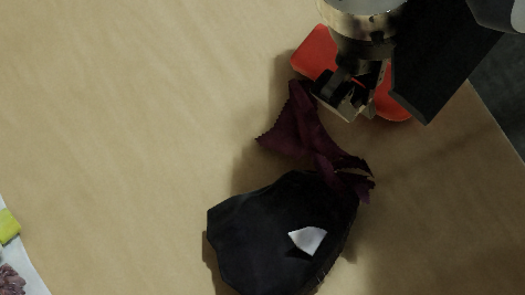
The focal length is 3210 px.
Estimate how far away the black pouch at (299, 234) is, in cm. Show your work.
Actual size: about 11.8 cm
Edge pixels: (220, 270), (356, 209)
Apparent size = sqrt((356 - 220)^2 + (270 - 209)^2) = 149 px
Depth = focal length * actual size / apparent size = 3210 * 11.8 / 149 = 254.2 cm
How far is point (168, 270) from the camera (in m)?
2.59
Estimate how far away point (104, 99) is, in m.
2.69
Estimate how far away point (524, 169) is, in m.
2.53
